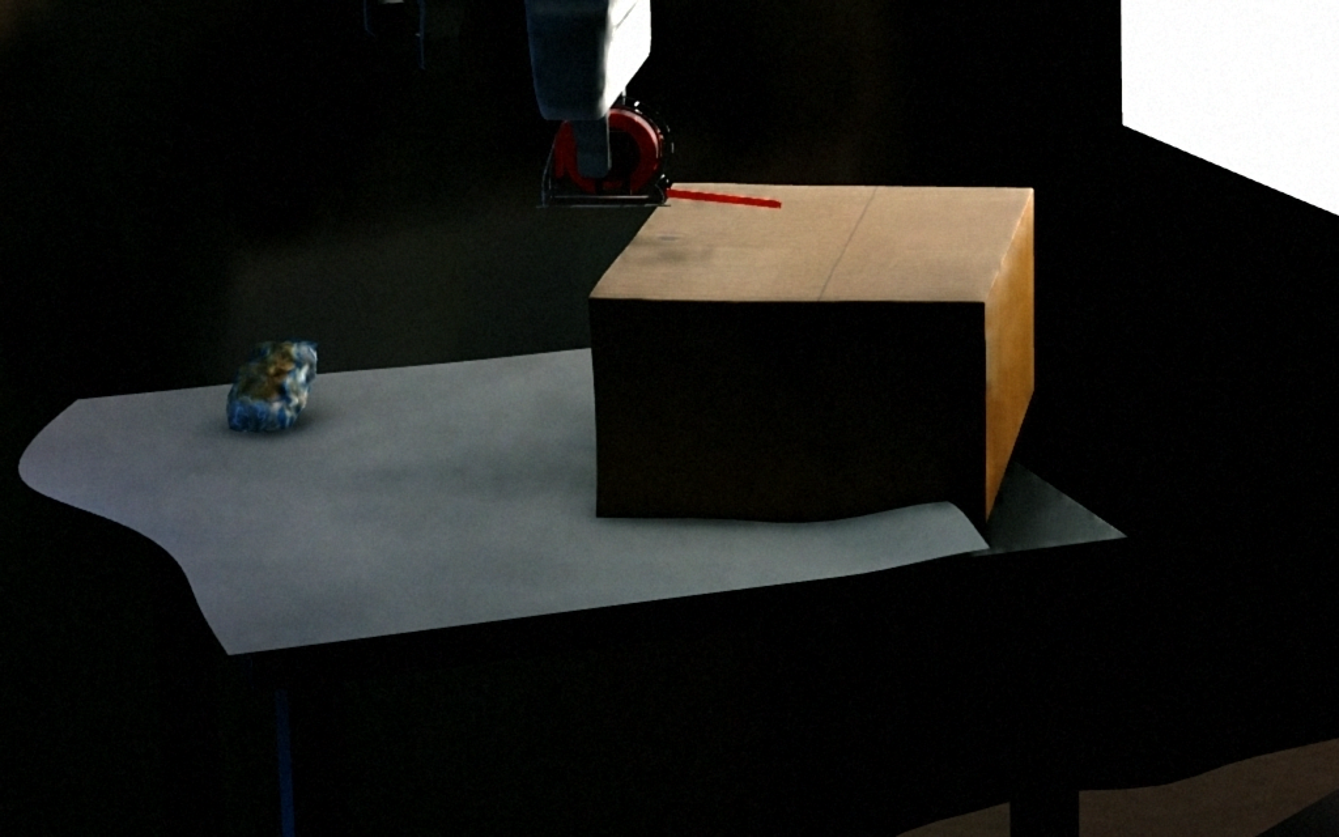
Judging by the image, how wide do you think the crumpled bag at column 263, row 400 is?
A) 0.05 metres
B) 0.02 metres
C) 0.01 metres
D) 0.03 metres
A
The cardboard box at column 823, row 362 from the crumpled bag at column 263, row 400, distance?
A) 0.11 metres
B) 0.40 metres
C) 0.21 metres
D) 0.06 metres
B
